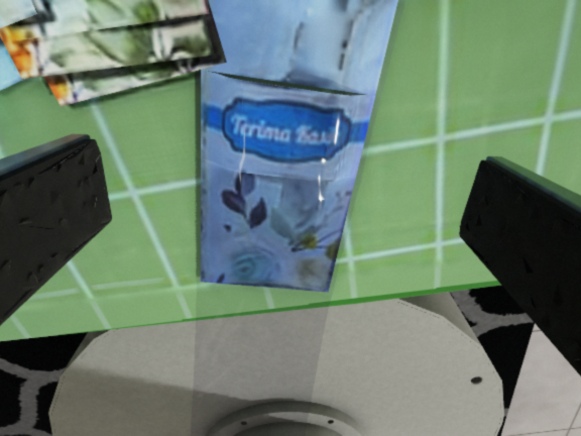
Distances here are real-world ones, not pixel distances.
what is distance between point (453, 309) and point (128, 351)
About 0.316 m apart.
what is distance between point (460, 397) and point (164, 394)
About 0.308 m apart.
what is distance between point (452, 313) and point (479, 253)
About 0.286 m apart.
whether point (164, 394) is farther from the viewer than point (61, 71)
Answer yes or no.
Yes
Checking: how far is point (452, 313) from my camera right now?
The depth is 0.333 m.
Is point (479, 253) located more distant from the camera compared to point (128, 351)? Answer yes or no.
No
